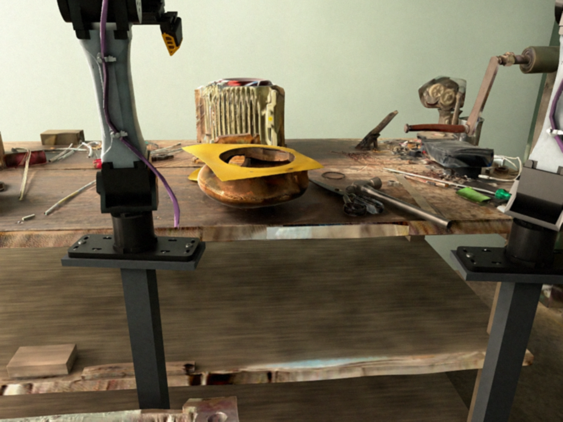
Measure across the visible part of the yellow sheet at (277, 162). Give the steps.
Real size ~ 22.6 cm
Opposite edges: (204, 162), (318, 162)
Size in the image = 318 - 204 = 114 px
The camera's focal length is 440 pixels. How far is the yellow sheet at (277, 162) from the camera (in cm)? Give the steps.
Distance from the camera = focal length * real size / size in the image = 440 * 22.6 / 114 = 87.2 cm
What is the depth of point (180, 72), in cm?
213.8
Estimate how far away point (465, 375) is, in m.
1.867
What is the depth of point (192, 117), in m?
2.223
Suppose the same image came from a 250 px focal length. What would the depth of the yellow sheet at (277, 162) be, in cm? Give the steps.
Distance from the camera = focal length * real size / size in the image = 250 * 22.6 / 114 = 49.6 cm
